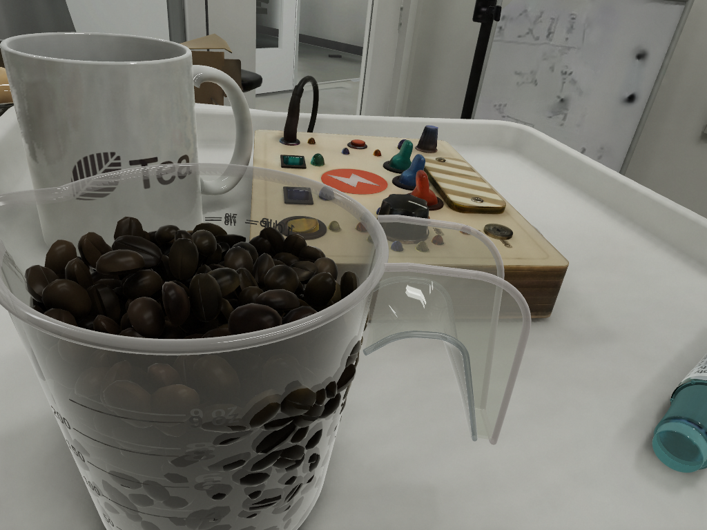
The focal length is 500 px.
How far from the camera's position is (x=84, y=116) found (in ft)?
0.69

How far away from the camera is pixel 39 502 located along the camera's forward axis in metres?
0.14

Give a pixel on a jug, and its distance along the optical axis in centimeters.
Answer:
(132, 419), 8.9 centimeters

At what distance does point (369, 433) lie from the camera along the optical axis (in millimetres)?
175

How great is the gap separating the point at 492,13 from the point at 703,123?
113.5 cm

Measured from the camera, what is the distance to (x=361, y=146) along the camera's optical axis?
14.00 inches

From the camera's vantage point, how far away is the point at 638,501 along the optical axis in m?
0.16

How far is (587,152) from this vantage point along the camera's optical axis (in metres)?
1.72

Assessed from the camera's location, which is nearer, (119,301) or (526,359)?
(119,301)

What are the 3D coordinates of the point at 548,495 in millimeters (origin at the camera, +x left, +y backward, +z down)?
(-63, -161, 75)

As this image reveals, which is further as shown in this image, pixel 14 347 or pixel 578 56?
pixel 578 56

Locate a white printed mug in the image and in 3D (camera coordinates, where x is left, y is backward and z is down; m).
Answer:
(122,79), at (0.097, -0.209, -0.078)

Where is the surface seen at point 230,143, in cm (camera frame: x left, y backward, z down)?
(10.4, -42.1, -10.3)

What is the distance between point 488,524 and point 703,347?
0.16m

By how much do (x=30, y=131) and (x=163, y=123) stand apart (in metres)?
0.06

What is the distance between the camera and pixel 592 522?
0.506 feet

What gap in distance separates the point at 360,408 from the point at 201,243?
0.300 feet

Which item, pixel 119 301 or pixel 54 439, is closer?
pixel 119 301

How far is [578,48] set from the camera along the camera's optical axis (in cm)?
165.4
